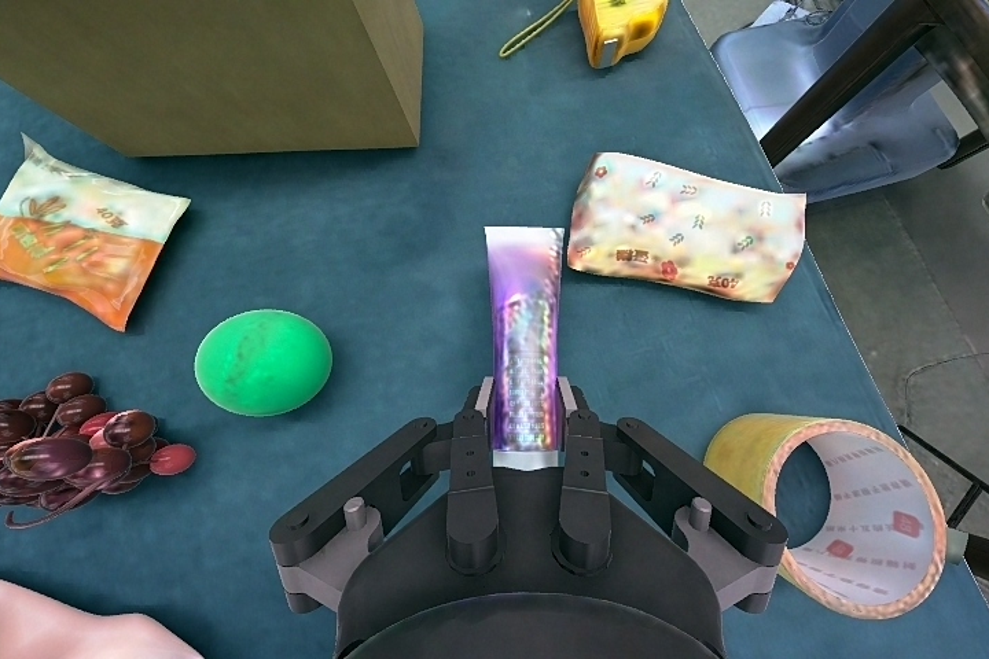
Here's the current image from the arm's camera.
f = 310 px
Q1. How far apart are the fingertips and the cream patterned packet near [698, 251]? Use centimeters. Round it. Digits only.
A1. 15

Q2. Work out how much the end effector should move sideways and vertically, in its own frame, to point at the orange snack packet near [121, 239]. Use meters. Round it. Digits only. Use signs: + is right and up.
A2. [-0.28, 0.08]

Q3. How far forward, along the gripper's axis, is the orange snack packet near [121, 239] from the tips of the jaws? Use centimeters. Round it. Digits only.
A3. 7

